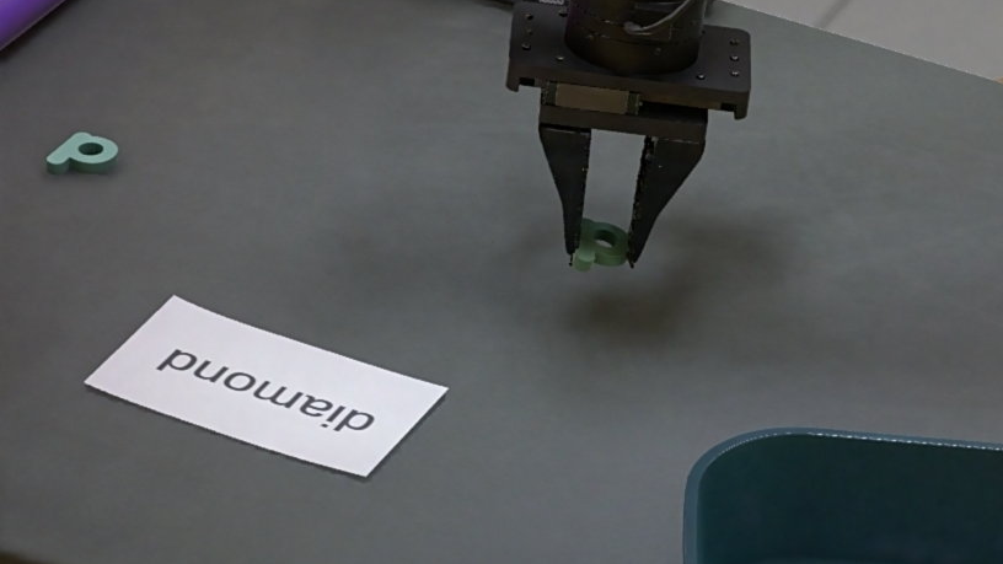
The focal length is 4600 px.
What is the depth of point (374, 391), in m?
1.928
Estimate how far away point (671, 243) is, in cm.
206.3
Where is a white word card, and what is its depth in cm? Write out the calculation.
Location: (363, 414)
Edges: (126, 340), (405, 434)
Size in pixels = sqrt((405 - 126)^2 + (434 - 340)^2) = 294 px
Real size: about 13.0 cm
Distance from the camera = focal length * real size / size in pixels = 4600 * 13.0 / 294 = 203.4 cm
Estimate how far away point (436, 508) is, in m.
1.862
